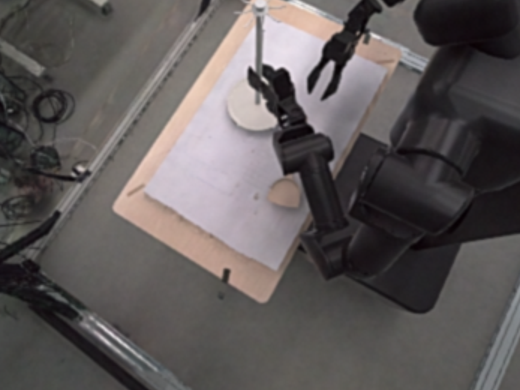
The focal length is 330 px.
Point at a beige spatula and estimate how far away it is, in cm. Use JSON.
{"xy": [286, 185], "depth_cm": 105.9}
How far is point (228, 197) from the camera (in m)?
1.069
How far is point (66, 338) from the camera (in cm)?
158.2
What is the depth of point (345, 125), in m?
1.097
